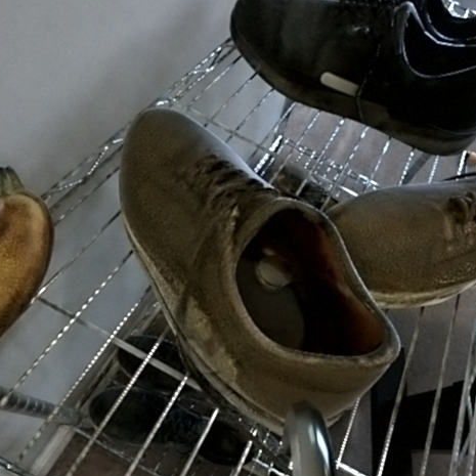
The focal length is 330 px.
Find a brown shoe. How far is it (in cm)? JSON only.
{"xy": [215, 234], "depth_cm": 19.4}
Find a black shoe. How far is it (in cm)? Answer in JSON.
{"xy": [288, 40], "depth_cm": 35.0}
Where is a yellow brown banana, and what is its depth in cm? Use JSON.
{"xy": [7, 276], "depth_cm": 18.7}
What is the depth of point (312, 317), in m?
0.232
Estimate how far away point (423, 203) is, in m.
0.257
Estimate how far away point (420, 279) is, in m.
0.252
